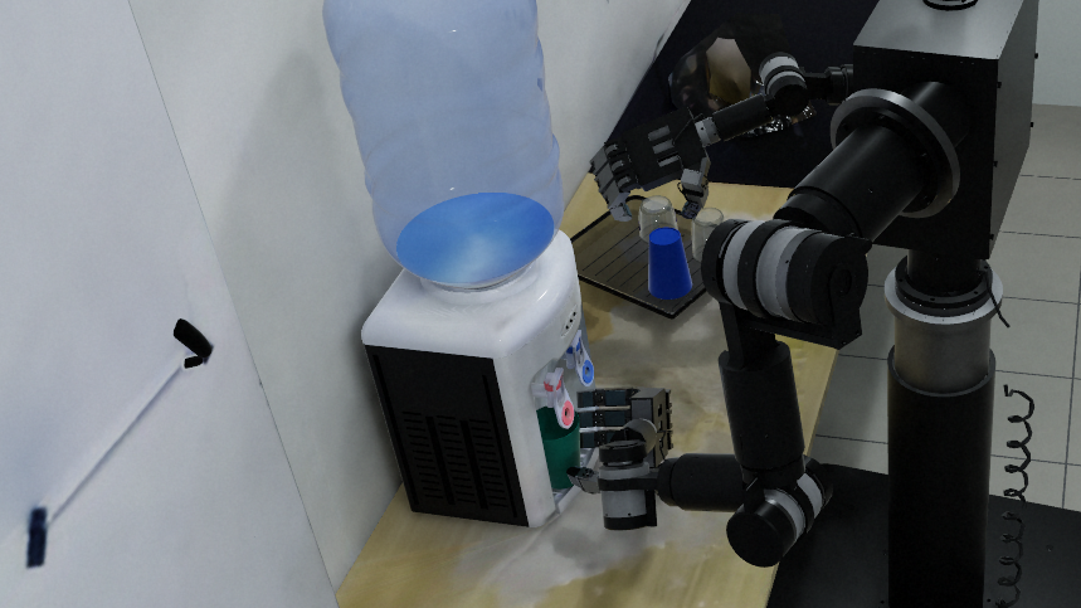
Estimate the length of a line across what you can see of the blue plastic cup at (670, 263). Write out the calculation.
Real span ~ 12.9 cm
Edge pixels: (670, 227), (670, 299)
Span in pixels = 299 - 227 = 72 px
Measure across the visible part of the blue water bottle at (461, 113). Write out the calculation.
Real span ~ 24.8 cm
Edge pixels: (357, 141), (546, 92)
Span in pixels = sqrt((546 - 357)**2 + (141 - 92)**2) = 195 px
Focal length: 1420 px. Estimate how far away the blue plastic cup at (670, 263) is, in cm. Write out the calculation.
Distance = focal length * real span / span in pixels = 1420 * 12.9 / 72 = 254.4 cm
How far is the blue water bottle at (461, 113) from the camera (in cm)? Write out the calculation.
Distance = focal length * real span / span in pixels = 1420 * 24.8 / 195 = 180.6 cm
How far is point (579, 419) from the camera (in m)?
2.177
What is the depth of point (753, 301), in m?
1.478
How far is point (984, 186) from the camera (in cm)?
169.3
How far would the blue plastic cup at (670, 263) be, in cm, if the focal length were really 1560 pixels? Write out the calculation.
Distance = focal length * real span / span in pixels = 1560 * 12.9 / 72 = 279.5 cm
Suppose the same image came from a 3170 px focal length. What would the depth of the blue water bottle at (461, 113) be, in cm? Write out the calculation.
Distance = focal length * real span / span in pixels = 3170 * 24.8 / 195 = 403.2 cm
